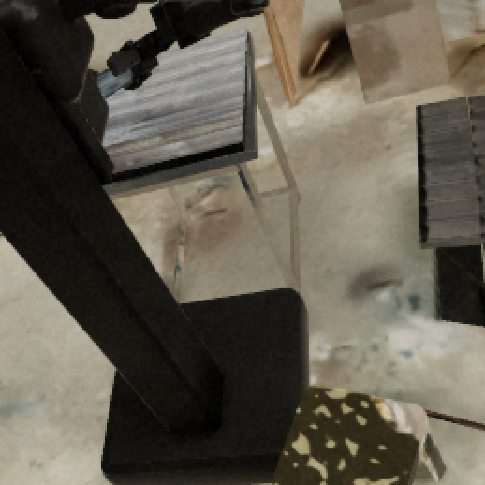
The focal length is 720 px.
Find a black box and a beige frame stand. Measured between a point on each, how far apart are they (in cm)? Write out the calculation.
Black box: pixel (454, 212), depth ≈ 179.6 cm
Beige frame stand: pixel (291, 279), depth ≈ 219.2 cm
Offset across the image ≈ 36.1 cm
Depth offset = 219.2 − 179.6 = 39.6 cm
Distance = √(offset across the image² + depth offset²) = √(36.1² + 39.6²) = 53.6 cm
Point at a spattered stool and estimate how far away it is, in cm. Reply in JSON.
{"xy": [345, 467], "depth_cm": 151.5}
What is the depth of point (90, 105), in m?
1.43
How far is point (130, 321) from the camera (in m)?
1.54
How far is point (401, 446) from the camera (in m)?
1.49
